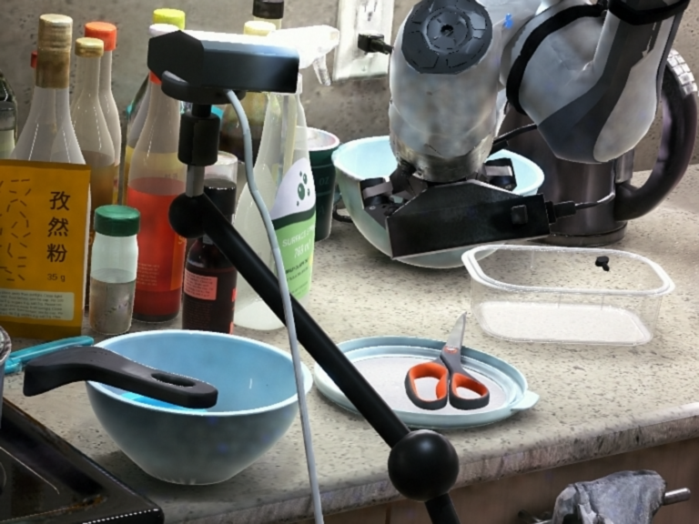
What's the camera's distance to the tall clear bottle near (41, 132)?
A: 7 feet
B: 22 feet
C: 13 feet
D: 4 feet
A: 7 feet
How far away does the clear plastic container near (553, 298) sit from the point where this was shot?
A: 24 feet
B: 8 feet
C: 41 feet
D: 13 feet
B: 8 feet
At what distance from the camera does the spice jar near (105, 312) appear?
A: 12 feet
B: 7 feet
B: 7 feet
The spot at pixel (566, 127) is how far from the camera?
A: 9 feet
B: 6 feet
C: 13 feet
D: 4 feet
B: 6 feet
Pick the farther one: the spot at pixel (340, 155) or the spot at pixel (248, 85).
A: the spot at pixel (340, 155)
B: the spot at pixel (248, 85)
A: the spot at pixel (340, 155)
